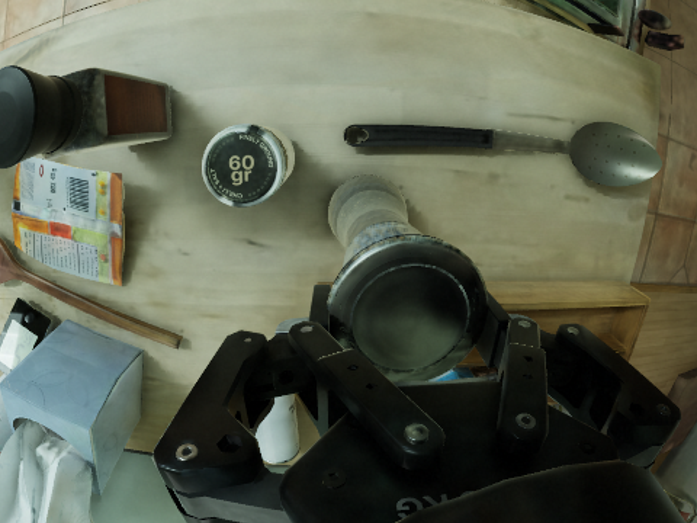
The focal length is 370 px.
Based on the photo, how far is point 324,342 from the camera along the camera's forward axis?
0.11m

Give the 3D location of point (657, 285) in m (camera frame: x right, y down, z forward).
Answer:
(1.569, 0.087, 1.432)

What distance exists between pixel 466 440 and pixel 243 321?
0.31 meters

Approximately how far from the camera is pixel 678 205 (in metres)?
1.30

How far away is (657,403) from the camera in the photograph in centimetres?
7.5

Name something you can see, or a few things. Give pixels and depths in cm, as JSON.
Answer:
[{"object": "metal spoon", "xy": [620, 166], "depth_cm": 29.5}, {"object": "blue tissue box", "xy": [80, 379], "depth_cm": 27.6}, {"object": "glass spice jar", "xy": [60, 116], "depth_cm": 14.4}]

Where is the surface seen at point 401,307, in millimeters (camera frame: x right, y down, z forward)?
(20, 17, 136)

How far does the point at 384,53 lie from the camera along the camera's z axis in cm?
27.7

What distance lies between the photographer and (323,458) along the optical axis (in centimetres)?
7.0

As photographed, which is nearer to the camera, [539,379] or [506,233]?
[539,379]

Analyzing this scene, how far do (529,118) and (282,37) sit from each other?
0.23 meters

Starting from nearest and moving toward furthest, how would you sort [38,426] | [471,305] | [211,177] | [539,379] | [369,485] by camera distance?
[369,485] → [539,379] → [471,305] → [211,177] → [38,426]

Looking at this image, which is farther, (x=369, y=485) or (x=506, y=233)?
(x=506, y=233)

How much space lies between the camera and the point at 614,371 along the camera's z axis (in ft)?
0.30

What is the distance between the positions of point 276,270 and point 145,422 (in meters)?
0.28

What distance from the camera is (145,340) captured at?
0.35 m

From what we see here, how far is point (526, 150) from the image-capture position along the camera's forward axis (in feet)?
0.99

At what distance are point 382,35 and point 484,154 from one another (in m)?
0.14
